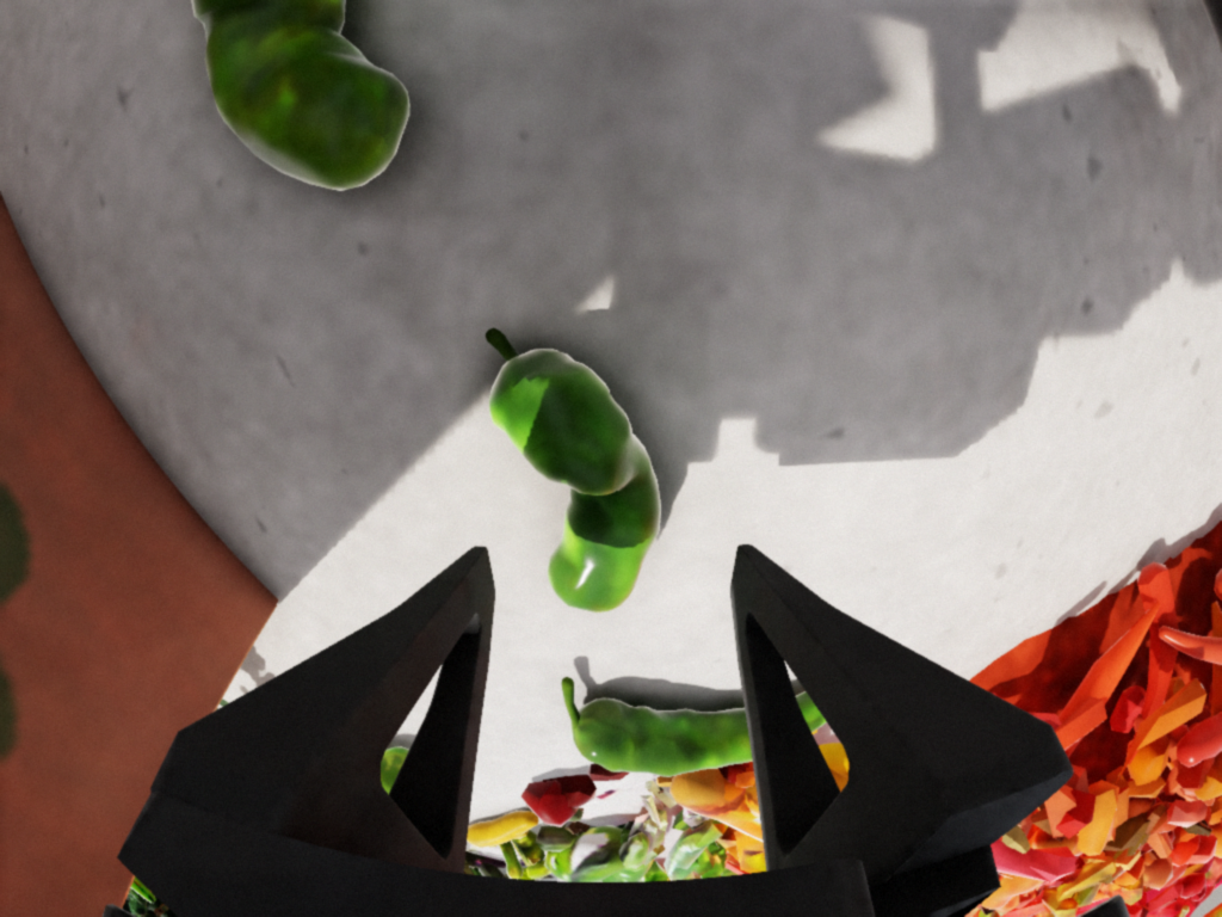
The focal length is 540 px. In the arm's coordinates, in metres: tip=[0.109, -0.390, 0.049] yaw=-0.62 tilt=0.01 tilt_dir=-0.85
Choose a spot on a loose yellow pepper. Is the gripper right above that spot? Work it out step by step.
Loose yellow pepper: at (493, 832)
Where the gripper would land: (611, 540)
Offset right in the image ~ -0.068 m
Offset up in the image ~ -0.229 m
Image right, in the arm's axes = (cos(yaw), sin(yaw)) = (cos(-0.62), sin(-0.62)) = (0.814, -0.581)
Image up, in the arm's axes = (-sin(yaw), cos(yaw)) = (0.581, 0.814)
Move = offset right * image right + offset up * image up = -0.068 * (0.814, -0.581) + (-0.229) * (0.581, 0.814) = (-0.188, -0.147) m
Target = tip + move = (0.109, -0.390) + (-0.188, -0.147) = (-0.079, -0.537) m
Length of the move = sqrt((-0.188)**2 + (-0.147)**2) = 0.239 m
Lined up (within 0.02 m)? 0.239 >= 0.02, so no
